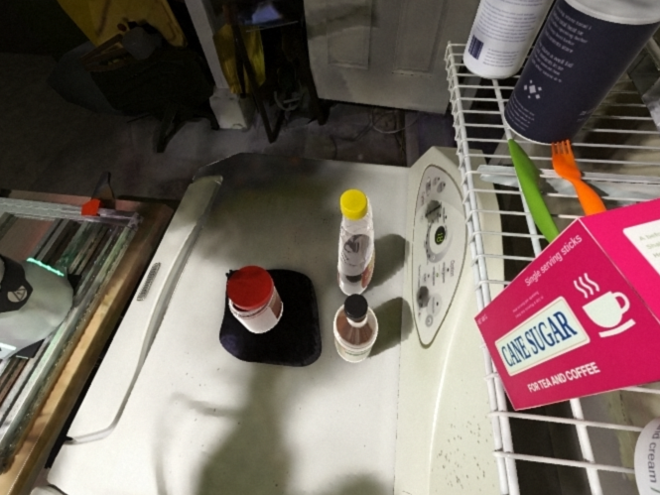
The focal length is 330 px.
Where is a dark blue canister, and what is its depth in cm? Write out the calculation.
Position in the image: (583, 40)
Edge pixels: (542, 27), (616, 83)
Apparent span = √((616 − 542)² + (83 − 27)²) = 93 px
Actual span ≈ 8.6 cm
Depth = focal length × actual span ÷ apparent span = 330 × 8.6 ÷ 93 = 30.5 cm
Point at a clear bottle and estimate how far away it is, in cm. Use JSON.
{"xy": [352, 274], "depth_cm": 52.3}
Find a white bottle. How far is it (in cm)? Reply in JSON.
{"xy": [500, 33], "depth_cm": 39.1}
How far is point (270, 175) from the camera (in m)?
0.766
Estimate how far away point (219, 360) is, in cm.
55.3
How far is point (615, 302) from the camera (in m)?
0.136
